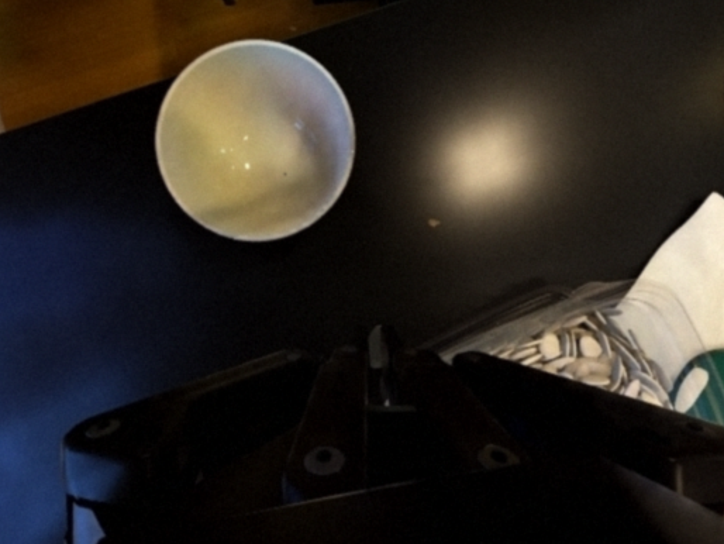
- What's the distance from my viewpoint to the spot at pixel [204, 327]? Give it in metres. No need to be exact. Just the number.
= 0.25
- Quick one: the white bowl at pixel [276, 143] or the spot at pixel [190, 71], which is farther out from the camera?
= white bowl at pixel [276, 143]
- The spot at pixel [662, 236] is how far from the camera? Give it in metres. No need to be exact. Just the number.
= 0.24
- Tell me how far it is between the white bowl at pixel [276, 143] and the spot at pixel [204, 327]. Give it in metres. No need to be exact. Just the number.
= 0.16
